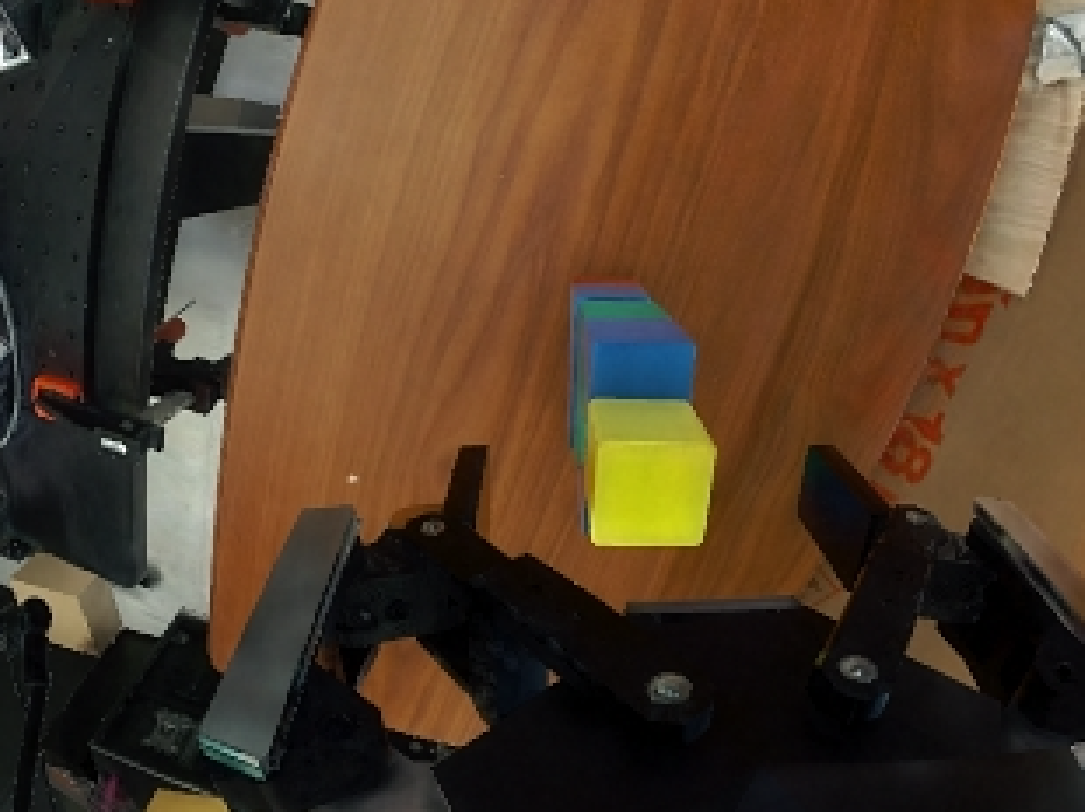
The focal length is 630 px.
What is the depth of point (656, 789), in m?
0.06
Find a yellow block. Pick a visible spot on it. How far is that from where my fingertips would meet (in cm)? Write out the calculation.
Where the fingertips would meet: pixel (644, 458), depth ≈ 16.8 cm
Yellow block: pixel (624, 456), depth ≈ 14.3 cm
Ahead = object depth - fingertip depth = 14.3 - 16.8 = -2.5 cm
Right of the fingertips ≈ -1.1 cm
Down from the fingertips ≈ -0.1 cm
Distance = √(ahead² + right² + down²) = √((-2.5)² + (-1.1)² + (-0.1)²) = 2.7 cm
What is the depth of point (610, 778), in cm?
6.6
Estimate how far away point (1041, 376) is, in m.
0.22
